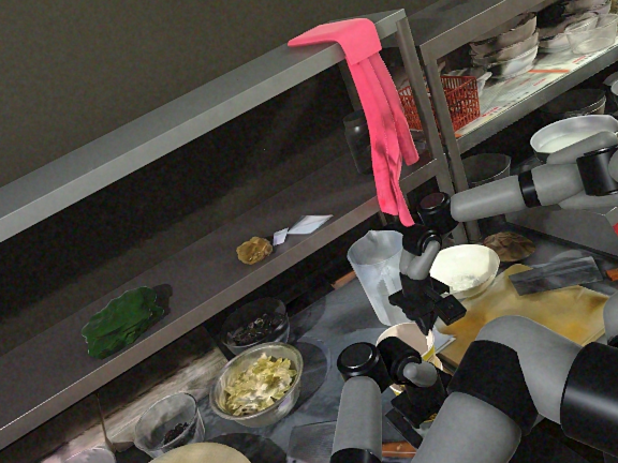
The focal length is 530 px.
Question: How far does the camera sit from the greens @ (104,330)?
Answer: About 1.14m

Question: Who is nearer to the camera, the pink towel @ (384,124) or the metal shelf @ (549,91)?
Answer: The pink towel

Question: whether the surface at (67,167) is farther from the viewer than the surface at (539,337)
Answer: Yes

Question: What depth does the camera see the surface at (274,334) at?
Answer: About 1.39m

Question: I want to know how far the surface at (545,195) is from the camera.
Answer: About 0.89m

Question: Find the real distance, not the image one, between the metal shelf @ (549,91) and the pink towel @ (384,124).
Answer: About 0.60m

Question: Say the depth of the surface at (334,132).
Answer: About 1.67m

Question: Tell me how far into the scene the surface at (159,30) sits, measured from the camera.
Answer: About 1.35m

